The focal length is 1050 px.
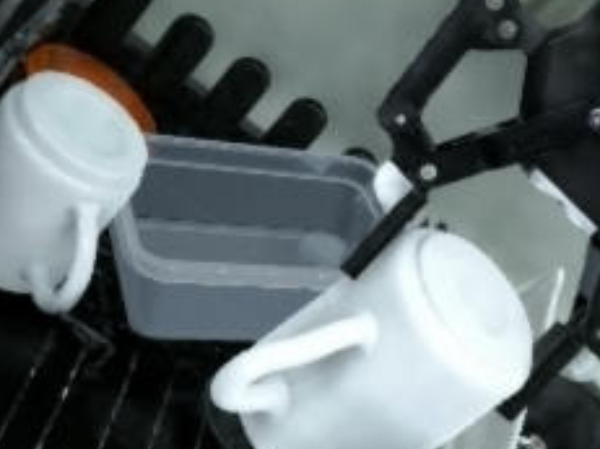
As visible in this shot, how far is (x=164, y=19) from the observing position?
29.98 inches

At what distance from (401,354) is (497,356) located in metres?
0.032

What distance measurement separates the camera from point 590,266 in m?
0.362

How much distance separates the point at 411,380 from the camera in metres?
0.335

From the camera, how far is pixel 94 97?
56.8 cm

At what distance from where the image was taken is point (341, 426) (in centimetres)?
35.1

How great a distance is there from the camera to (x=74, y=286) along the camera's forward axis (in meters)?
0.535

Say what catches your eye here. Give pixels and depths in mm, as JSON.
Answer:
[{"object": "white mug", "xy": [42, 172], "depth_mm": 524}, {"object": "white cup", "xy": [419, 380], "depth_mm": 334}]

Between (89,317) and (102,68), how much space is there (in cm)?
15.8

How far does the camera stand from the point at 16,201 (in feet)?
1.753

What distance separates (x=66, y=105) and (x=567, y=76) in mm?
292

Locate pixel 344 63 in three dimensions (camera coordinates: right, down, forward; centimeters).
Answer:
(3.2, -11.3, 76.2)

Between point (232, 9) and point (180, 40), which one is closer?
point (180, 40)

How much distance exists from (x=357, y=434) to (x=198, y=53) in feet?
1.303

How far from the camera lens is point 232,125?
718 mm

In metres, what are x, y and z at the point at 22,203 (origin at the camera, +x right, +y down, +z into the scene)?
(-0.132, -0.009, 0.534)
